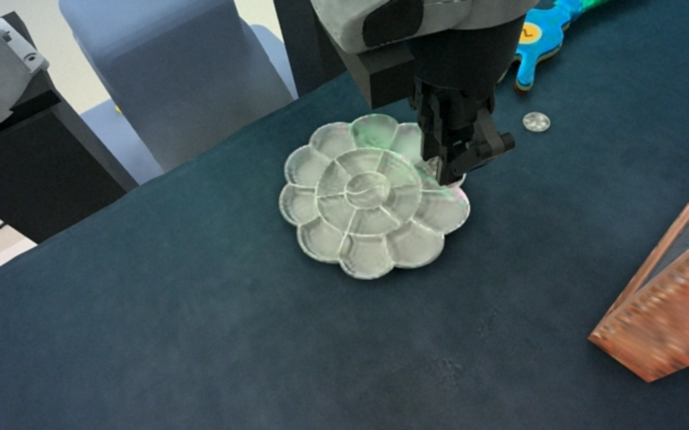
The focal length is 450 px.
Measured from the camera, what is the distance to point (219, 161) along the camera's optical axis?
45.3 centimetres

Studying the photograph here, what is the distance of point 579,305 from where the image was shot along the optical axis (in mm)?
339

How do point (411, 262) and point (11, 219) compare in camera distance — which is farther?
point (11, 219)

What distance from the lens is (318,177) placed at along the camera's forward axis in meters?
0.425

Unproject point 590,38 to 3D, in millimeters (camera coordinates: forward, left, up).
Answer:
(488, -270, 193)

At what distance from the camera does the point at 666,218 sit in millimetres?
369

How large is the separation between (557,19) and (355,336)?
0.399 m

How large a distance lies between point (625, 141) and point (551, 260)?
14.9cm

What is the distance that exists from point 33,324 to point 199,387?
0.165m

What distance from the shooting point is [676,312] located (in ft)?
0.789

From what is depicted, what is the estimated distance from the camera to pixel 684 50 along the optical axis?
0.464 meters

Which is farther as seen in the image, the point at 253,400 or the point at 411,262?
the point at 411,262

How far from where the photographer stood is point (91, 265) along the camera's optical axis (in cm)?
40.5

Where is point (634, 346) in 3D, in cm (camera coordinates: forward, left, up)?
(28.9, -18.8, -8.5)

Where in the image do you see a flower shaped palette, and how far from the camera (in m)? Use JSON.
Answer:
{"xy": [337, 194], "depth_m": 0.401}

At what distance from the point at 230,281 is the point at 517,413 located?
0.242 m

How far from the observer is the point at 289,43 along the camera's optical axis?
2.612 feet

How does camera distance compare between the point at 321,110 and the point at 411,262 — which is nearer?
the point at 411,262
